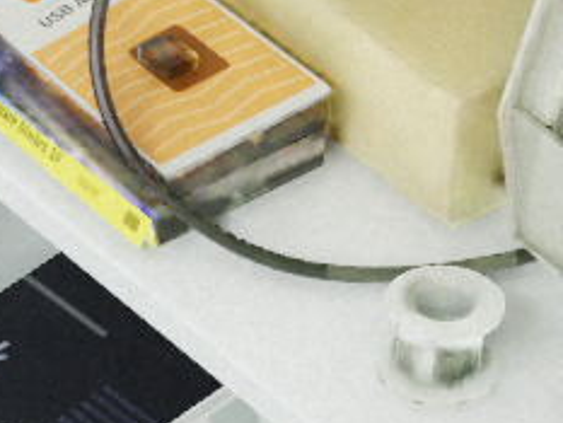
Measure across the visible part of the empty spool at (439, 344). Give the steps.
Actual size ~ 5.2 cm
Edges: (433, 405), (448, 265)
Size in pixels = sqrt((448 - 433)**2 + (405 - 265)**2) = 141 px
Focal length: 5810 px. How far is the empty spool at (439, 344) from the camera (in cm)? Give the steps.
Distance from the camera = focal length * actual size / size in pixels = 5810 * 5.2 / 141 = 214.3 cm
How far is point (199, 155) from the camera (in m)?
2.18
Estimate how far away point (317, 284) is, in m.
2.18
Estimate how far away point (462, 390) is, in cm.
212.1
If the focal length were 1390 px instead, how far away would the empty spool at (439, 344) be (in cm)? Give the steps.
Distance from the camera = focal length * actual size / size in pixels = 1390 * 5.2 / 141 = 51.3 cm
